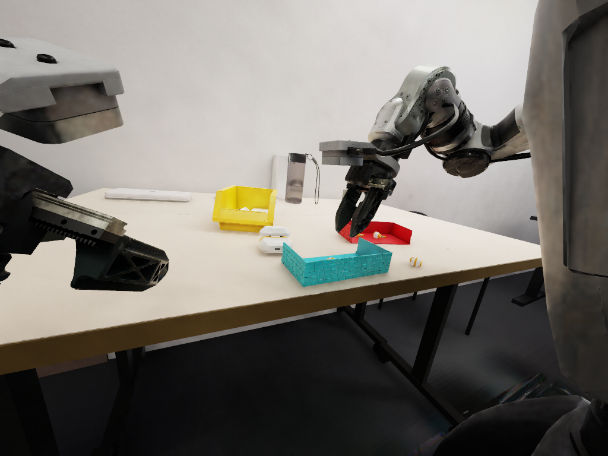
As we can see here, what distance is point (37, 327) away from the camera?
0.17 m

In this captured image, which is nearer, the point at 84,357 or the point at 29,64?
the point at 29,64

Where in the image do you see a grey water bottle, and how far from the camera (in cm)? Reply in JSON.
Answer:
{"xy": [295, 188], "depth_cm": 85.3}

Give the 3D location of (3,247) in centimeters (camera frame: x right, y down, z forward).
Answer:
(-11.9, 0.8, 8.5)

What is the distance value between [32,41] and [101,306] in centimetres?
19.3

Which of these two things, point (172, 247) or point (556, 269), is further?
point (172, 247)

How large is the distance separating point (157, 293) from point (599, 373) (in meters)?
0.33

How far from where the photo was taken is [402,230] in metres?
0.51

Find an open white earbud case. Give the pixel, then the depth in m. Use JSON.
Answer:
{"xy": [274, 245], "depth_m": 0.343}

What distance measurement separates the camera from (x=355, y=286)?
0.28 m

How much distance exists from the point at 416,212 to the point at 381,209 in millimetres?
564

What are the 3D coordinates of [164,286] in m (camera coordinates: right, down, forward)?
(-0.152, 0.064, 0.236)

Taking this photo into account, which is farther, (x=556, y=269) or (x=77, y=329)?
(x=77, y=329)

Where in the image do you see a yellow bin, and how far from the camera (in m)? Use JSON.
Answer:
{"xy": [244, 196], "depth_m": 0.574}

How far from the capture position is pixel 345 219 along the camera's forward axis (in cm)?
32.9

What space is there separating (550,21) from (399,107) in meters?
0.18

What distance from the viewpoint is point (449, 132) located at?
309mm

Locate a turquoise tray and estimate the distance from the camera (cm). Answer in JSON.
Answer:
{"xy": [307, 272], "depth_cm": 26.0}

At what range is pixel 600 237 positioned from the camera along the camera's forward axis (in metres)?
0.10

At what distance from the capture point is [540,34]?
0.12 metres

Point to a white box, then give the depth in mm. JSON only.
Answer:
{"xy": [173, 195], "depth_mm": 656}

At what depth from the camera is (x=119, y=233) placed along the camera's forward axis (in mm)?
100
